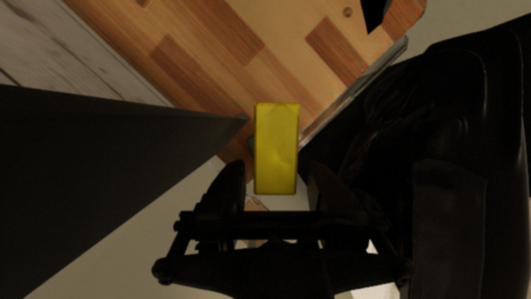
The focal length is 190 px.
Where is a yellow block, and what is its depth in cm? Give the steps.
Position in the image: (281, 134)
Edge pixels: (277, 102), (277, 195)
Apparent span = 195 - 102 = 93 px
Physical span ≈ 5.9 cm
Depth = focal length * physical span / apparent span = 190 * 5.9 / 93 = 12.1 cm
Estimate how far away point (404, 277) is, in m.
0.070
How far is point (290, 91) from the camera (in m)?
0.193
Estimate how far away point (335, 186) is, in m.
0.101
